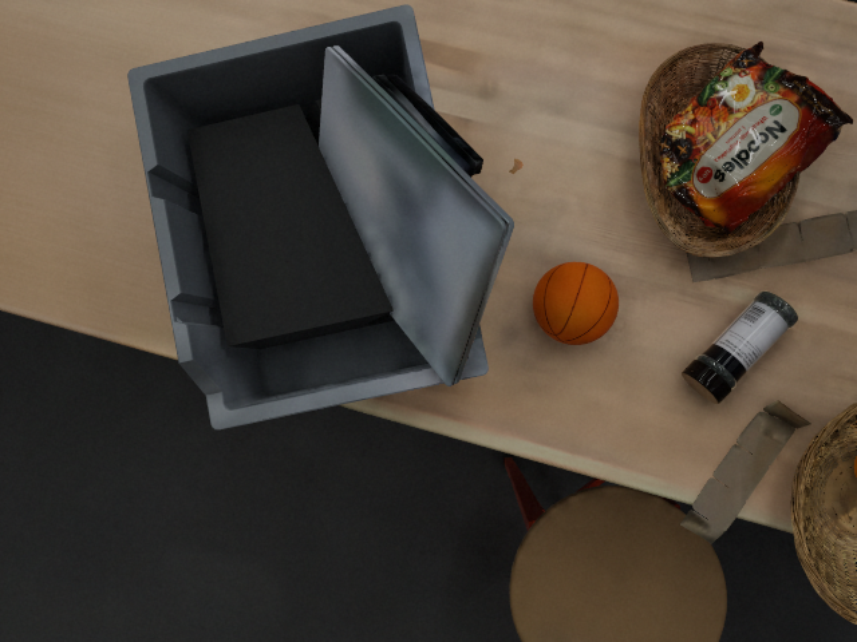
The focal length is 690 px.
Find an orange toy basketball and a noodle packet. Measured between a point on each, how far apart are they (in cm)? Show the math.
Orange toy basketball: at (591, 297), depth ≈ 69.2 cm
Noodle packet: at (757, 117), depth ≈ 69.5 cm
Offset across the image ≈ 24.8 cm
Depth offset = 69.5 - 69.2 = 0.3 cm
Straight-line distance = √(offset across the image² + depth offset²) = √(24.8² + 0.3²) = 24.8 cm
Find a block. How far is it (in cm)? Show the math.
Position in the image: (256, 226)
Edges: (263, 112), (312, 338)
Apparent size = √((312 - 263)² + (338 - 112)²) = 231 px
Real size ≈ 23.3 cm
Depth = focal length × real size / apparent size = 690 × 23.3 / 231 = 69.6 cm
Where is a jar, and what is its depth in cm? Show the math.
Position in the image: (729, 347)
Edges: (715, 371), (784, 300)
Apparent size = √((784 - 715)² + (371 - 300)²) = 99 px
Real size ≈ 10.3 cm
Depth = focal length × real size / apparent size = 690 × 10.3 / 99 = 71.8 cm
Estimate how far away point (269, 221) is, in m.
0.69
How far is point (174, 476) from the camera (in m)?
1.81
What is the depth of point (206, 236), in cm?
69.1
